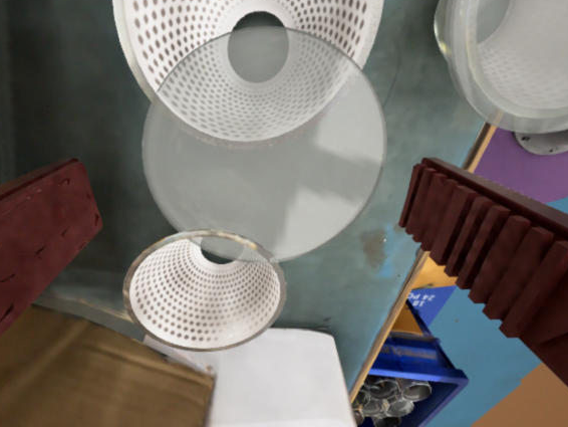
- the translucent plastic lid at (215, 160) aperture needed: 83 millimetres.
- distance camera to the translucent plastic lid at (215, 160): 92 millimetres.
